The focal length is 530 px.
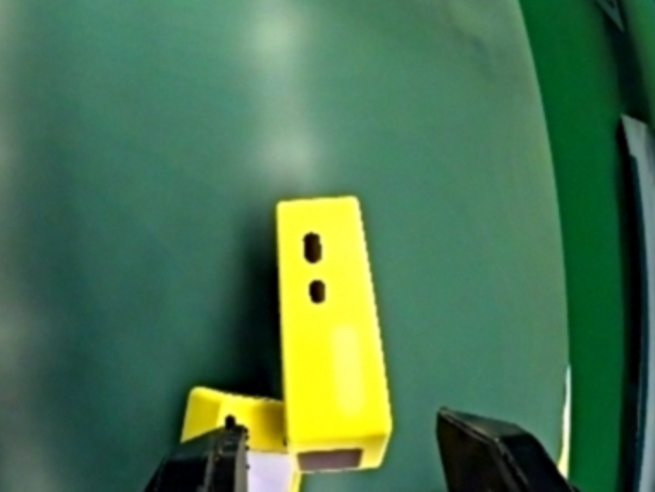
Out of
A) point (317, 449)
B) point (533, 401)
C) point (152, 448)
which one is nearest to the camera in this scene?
point (317, 449)

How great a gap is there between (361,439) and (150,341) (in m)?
0.06

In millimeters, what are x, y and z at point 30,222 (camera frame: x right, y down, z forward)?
(-67, -7, 106)

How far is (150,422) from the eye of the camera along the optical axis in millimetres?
118

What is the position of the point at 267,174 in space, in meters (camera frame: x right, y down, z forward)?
(-0.017, -0.020, 0.148)

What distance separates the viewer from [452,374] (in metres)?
0.19

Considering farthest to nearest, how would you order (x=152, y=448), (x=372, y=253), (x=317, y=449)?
(x=372, y=253) → (x=152, y=448) → (x=317, y=449)

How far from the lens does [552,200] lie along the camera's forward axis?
0.833ft

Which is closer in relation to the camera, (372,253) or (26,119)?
(26,119)

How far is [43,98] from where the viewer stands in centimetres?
11.1

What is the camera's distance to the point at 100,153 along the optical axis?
0.390 feet

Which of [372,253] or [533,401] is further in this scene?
[533,401]

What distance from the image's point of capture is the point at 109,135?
4.75 inches

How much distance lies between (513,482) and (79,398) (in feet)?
0.31

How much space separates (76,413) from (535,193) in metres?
0.22

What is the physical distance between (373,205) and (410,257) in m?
0.02

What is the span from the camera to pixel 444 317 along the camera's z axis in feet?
0.62

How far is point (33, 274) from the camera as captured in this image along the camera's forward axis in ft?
0.35

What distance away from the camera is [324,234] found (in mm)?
120

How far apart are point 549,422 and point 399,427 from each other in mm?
112

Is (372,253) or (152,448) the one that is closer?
(152,448)

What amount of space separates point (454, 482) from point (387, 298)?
0.09 meters

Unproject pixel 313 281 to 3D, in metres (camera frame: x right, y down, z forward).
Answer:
(-0.003, 0.007, 0.111)
